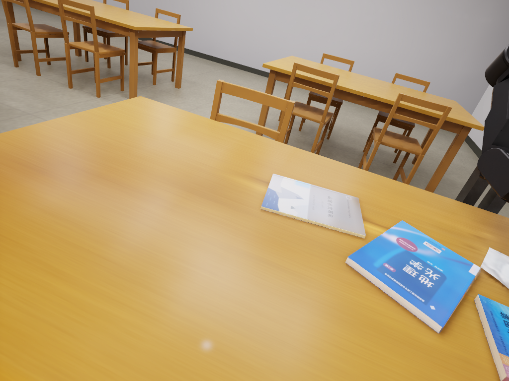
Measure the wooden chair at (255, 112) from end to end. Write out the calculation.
Real span ≈ 37.3 cm
Edges: (213, 100), (289, 122)
Span in the image = √((289 − 213)² + (122 − 100)²) = 79 px
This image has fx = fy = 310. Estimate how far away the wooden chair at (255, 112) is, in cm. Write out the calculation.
Depth = focal length × real span / span in the image = 310 × 37.3 / 79 = 146.4 cm
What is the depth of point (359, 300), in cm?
59.1
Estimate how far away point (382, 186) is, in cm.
105.5
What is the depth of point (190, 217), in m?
0.695
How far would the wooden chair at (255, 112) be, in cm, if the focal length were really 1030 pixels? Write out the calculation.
Depth = focal length × real span / span in the image = 1030 × 37.3 / 79 = 486.3 cm
